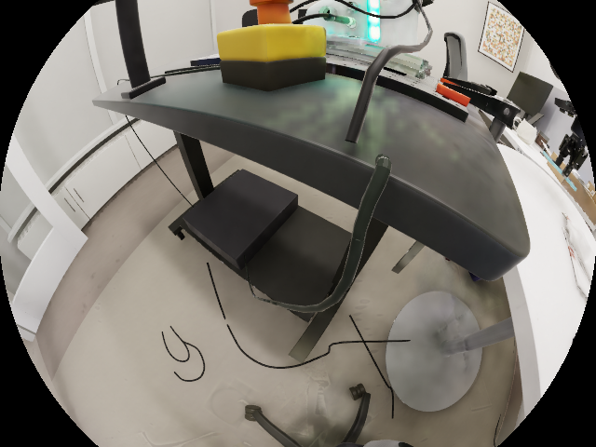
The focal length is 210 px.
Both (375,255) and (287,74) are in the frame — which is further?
(375,255)

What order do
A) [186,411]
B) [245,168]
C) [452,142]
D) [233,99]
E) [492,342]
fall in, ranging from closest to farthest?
1. [452,142]
2. [233,99]
3. [492,342]
4. [186,411]
5. [245,168]

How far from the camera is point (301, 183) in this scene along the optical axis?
1291 millimetres

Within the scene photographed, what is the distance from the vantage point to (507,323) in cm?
34.2

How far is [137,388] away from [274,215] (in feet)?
3.408

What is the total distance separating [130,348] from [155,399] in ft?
0.882

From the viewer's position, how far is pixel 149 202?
116.8 cm

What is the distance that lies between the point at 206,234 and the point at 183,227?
0.231m

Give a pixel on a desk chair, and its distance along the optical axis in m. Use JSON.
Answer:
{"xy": [457, 54], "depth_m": 0.568}

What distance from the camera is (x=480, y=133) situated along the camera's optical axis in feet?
0.417

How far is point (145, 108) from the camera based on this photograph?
0.150 meters

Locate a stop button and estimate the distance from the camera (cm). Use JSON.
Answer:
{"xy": [271, 50], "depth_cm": 10.6}

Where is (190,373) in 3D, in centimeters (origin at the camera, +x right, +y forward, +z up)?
(-43.7, 60.1, -61.0)

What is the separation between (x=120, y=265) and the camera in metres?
0.864

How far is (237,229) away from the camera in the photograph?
0.799 m

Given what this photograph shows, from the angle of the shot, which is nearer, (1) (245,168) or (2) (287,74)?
(2) (287,74)

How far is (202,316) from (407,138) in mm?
934

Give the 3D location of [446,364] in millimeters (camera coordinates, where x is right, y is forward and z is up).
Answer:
(652, 587, -619)

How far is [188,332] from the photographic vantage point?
2.332 feet
